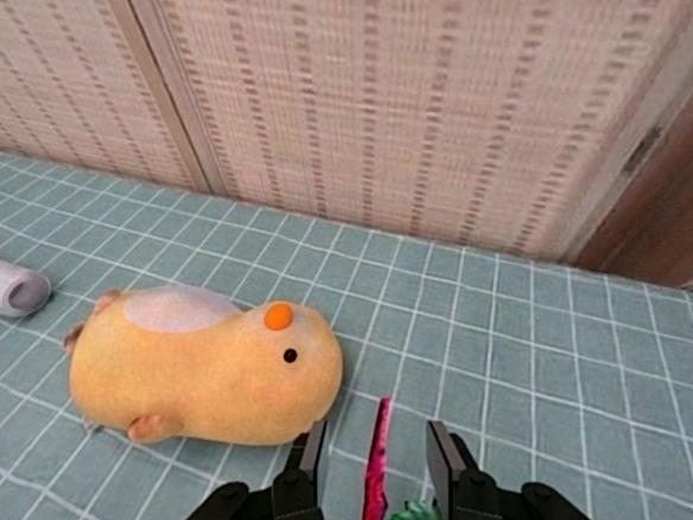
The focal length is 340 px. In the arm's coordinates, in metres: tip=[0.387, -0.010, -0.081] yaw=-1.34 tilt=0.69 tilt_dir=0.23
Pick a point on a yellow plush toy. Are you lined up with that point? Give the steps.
Yellow plush toy: pixel (279, 380)
Where the gripper would land if it went straight down: (376, 453)
Gap right in the picture ≈ -0.063 m
Gap up in the picture ≈ 0.048 m
Picture right, in the arm's axes = (cos(yaw), sin(yaw)) = (cos(-1.34), sin(-1.34)) = (0.229, -0.973)
Picture up, in the arm's axes = (-sin(yaw), cos(yaw)) = (0.973, 0.229)
Move = gap right × picture right + gap up × picture up = -0.063 × (0.229, -0.973) + 0.048 × (0.973, 0.229) = (0.032, 0.072) m
Target = tip + move = (0.387, -0.010) + (0.032, 0.072) = (0.419, 0.062) m
Distance to move = √(0.032² + 0.072²) = 0.079 m
Lined up (within 0.02 m)? 0.079 ≥ 0.02, so no
